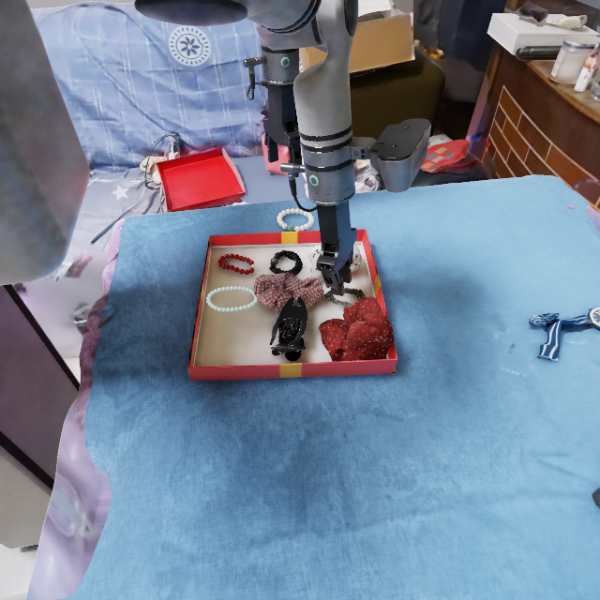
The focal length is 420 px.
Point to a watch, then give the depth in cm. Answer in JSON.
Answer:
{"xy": [553, 334], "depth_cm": 58.7}

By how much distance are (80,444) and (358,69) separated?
1.270m

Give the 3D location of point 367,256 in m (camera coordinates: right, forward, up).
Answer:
(0.110, 0.689, 0.071)

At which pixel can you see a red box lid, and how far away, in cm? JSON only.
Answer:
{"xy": [220, 173], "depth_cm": 147.2}

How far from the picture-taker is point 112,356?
0.559 m

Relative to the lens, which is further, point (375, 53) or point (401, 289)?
point (375, 53)

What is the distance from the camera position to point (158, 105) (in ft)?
5.025

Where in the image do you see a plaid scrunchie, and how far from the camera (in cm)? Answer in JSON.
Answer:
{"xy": [263, 290], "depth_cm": 62.2}

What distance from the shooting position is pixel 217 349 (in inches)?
22.51

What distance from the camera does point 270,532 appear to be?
421mm

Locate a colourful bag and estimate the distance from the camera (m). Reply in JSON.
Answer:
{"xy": [452, 152], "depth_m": 1.353}

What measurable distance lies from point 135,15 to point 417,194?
4.186ft

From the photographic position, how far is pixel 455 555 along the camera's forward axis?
0.409 meters

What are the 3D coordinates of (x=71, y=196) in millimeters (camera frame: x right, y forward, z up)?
(-228, 420, 103)

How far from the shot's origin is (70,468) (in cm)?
46.0

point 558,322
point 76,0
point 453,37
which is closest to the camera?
point 558,322

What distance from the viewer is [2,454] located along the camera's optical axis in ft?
1.812

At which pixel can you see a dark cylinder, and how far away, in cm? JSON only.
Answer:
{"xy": [540, 50], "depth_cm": 112.3}

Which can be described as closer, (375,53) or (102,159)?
(375,53)

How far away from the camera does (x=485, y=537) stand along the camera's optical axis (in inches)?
16.62

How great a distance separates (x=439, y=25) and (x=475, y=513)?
1.545 metres

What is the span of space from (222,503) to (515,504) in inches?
12.16

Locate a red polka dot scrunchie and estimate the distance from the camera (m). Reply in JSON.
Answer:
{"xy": [369, 325], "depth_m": 0.524}
